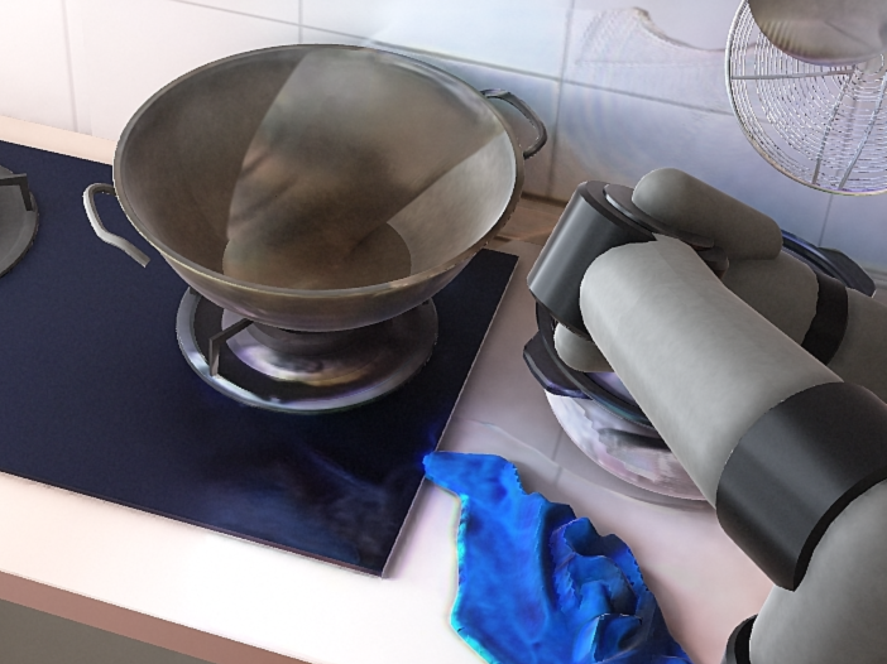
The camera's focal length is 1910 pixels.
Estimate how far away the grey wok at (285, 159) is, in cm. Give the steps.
True size ~ 32.1 cm
Edge pixels: (154, 94), (475, 254)
Size in the image = sqrt((475 - 154)**2 + (254 - 94)**2) = 359 px
Depth = focal length * true size / size in the image = 1910 * 32.1 / 359 = 170.8 cm
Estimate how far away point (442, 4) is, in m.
1.711
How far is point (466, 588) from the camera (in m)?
1.520
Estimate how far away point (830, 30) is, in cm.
146.4
